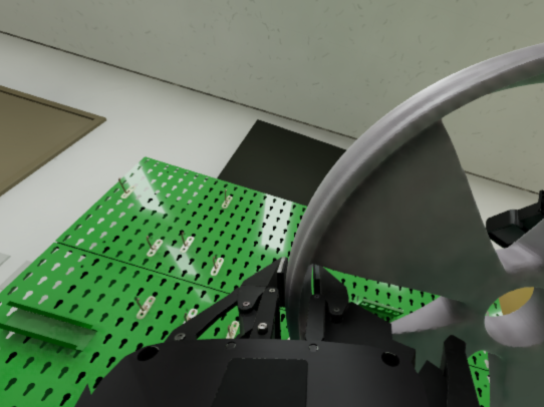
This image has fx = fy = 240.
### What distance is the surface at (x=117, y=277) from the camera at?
Maybe 97.4cm.

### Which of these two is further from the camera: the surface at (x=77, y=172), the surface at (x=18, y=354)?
It would be the surface at (x=77, y=172).

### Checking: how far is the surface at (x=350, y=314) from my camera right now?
The camera is 11.7cm from the surface at (x=350, y=314).

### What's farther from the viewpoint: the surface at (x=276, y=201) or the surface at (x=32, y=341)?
The surface at (x=276, y=201) is farther.

